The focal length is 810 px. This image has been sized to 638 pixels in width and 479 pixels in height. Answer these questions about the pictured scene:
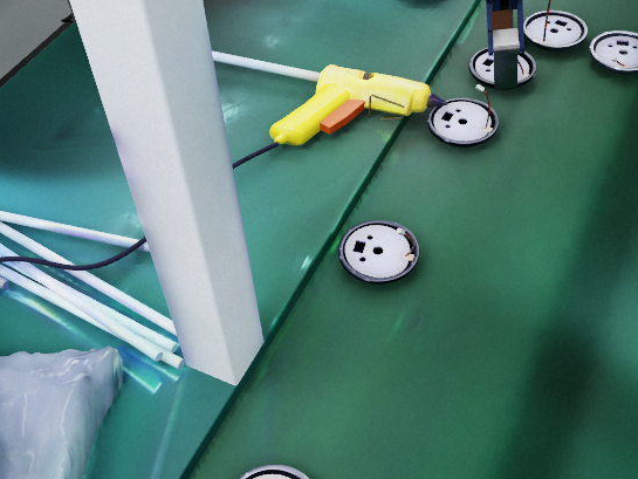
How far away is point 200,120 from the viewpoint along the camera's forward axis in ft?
1.382

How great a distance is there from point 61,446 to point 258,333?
156mm

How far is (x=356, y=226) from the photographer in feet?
2.243

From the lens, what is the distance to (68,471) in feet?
1.719

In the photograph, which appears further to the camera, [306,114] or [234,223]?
[306,114]

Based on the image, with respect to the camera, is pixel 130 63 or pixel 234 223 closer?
pixel 130 63

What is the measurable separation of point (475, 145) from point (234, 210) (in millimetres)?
331

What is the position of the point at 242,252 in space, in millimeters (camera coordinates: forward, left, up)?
(524, 50, -8)

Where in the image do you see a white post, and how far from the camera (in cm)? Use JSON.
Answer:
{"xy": [122, 33], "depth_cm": 36.6}

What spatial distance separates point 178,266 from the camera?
1.634 feet

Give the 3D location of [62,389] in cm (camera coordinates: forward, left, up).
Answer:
(55.3, 17.7, -10.4)

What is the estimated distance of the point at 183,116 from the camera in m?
0.404

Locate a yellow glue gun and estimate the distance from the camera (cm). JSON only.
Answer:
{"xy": [354, 95], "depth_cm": 76.5}

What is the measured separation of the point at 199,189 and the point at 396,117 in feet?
1.187

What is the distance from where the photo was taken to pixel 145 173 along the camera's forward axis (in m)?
0.440

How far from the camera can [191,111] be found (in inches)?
16.14

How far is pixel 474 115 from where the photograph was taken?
77.1 centimetres

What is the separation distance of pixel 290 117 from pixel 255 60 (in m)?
0.101

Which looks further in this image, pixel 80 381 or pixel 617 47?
pixel 617 47

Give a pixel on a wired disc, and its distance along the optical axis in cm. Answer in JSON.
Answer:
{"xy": [542, 33], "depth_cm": 85.3}
